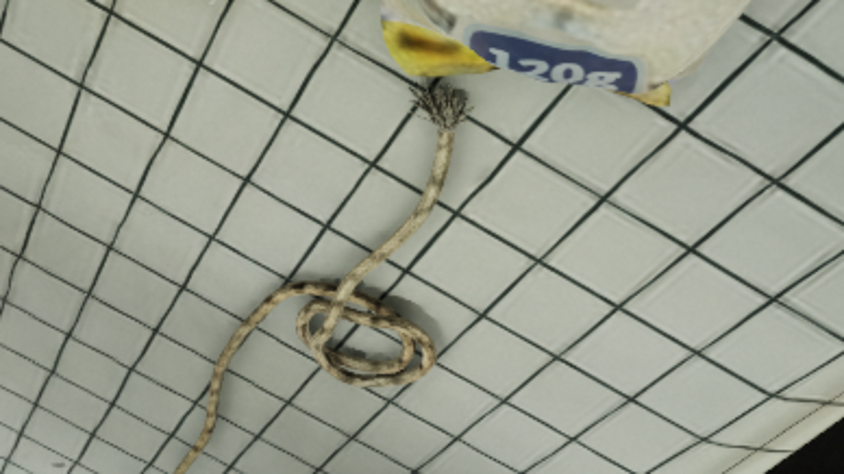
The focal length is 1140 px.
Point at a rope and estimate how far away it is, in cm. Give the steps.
Position in the image: (333, 312)
Opposite edges: (309, 280), (430, 367)
Size in the image = sqrt((430 - 309)**2 + (367 - 280)**2) = 149 px
Physical size ~ 6.8 cm
Depth = focal length * physical size / size in the image = 1140 * 6.8 / 149 = 52.0 cm
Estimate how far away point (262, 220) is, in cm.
49.3
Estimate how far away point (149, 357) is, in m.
0.605
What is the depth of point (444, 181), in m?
0.441
